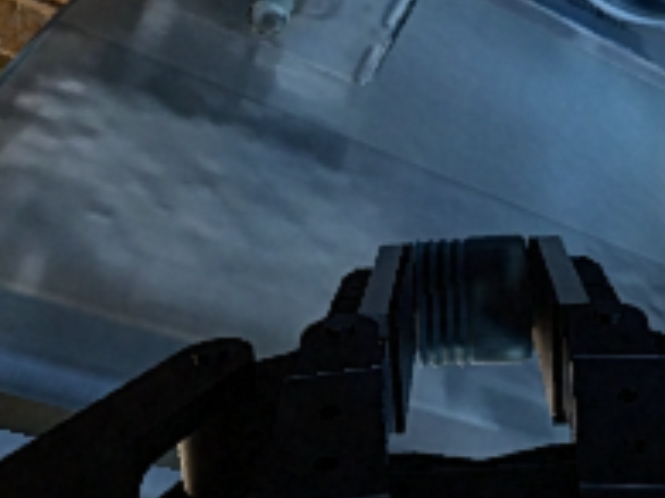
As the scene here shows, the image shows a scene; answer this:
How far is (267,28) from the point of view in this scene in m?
0.277

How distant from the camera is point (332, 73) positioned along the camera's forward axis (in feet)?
1.037

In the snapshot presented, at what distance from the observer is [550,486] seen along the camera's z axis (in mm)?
78

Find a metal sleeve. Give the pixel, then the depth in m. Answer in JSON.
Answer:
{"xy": [492, 312], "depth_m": 0.151}

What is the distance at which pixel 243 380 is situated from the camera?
11.1 centimetres

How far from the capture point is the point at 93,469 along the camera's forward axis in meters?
0.093

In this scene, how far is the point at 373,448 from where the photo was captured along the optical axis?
79mm
